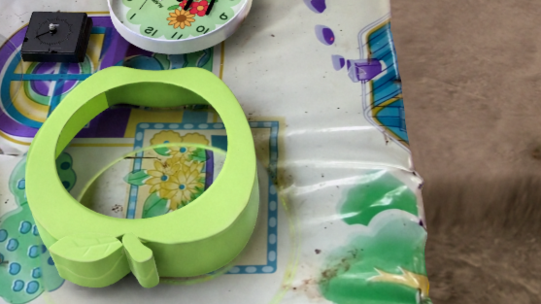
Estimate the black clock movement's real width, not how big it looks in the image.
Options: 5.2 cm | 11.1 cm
5.2 cm

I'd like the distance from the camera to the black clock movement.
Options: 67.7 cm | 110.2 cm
67.7 cm

